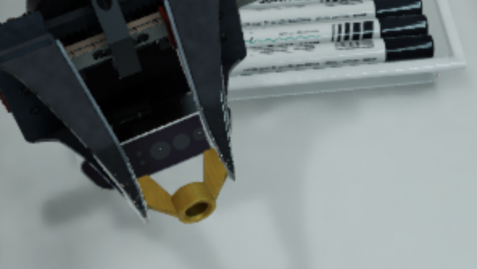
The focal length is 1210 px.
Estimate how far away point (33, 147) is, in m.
0.690
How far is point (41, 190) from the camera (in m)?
0.674
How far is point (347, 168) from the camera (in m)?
0.701
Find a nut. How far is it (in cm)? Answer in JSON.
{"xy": [197, 206], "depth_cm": 47.9}
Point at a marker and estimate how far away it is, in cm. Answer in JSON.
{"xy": [340, 33], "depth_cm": 73.8}
